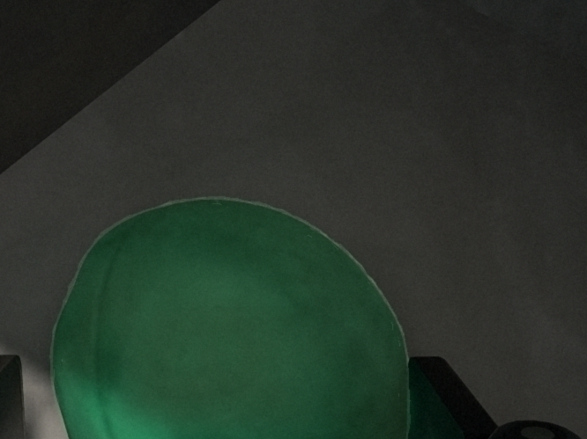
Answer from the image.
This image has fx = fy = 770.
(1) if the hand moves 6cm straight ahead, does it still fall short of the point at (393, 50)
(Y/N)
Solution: Y
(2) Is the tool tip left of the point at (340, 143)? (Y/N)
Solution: Y
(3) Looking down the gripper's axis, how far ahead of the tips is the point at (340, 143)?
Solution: 9.4cm
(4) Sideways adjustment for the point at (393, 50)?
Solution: right: 5.9cm
